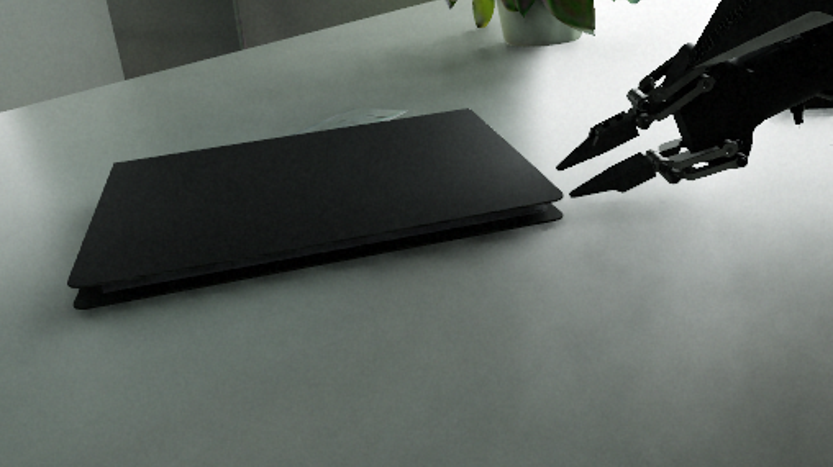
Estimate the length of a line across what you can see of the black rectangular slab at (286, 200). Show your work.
Actual size ≈ 32.2 cm
Endpoints: (83, 239), (522, 156)
Size in pixels = √((522 - 83)² + (239 - 156)²) = 447 px
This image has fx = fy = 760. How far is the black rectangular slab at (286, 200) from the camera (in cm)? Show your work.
Depth = focal length × actual size / size in pixels = 760 × 32.2 / 447 = 54.7 cm
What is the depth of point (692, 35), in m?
1.130
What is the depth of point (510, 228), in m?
0.514
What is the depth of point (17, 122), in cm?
100.4
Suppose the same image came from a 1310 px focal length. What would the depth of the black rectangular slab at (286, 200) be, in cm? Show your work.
Depth = focal length × actual size / size in pixels = 1310 × 32.2 / 447 = 94.4 cm
